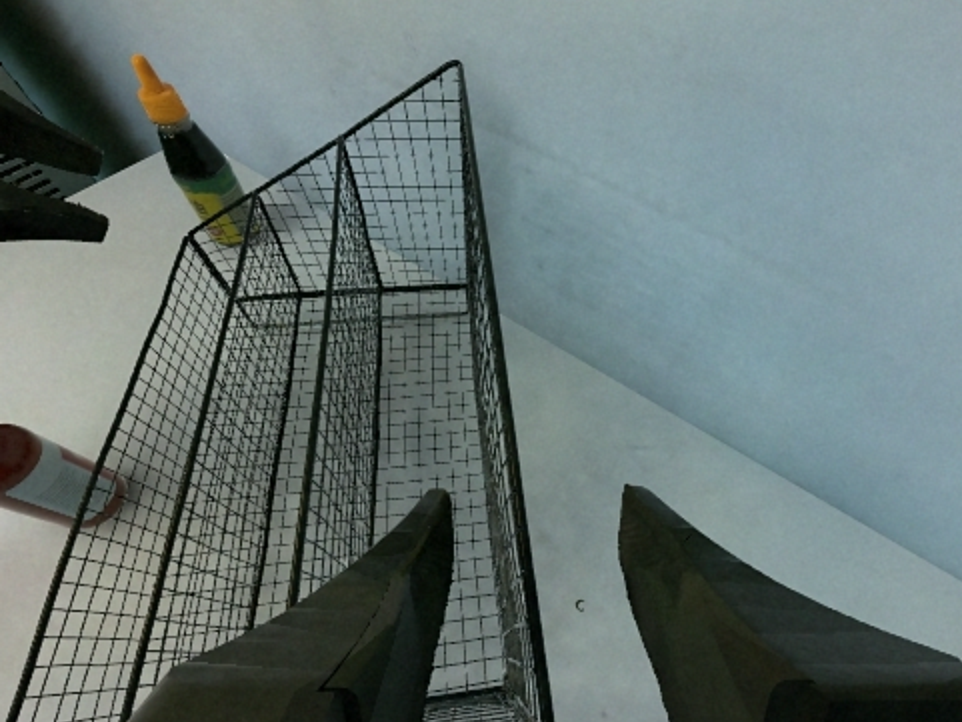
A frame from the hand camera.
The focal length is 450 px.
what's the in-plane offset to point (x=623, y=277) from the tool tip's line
right 3.1 inches, then up 1.5 inches
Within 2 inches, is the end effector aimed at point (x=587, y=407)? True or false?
false
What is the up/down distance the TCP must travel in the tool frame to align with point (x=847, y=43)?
up 5.8 inches
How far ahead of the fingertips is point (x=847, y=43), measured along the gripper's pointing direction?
5.4 inches
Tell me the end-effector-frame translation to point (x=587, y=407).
right 2.5 inches, then down 3.5 inches, then forward 12.2 inches
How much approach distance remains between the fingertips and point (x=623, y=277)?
10.6 inches
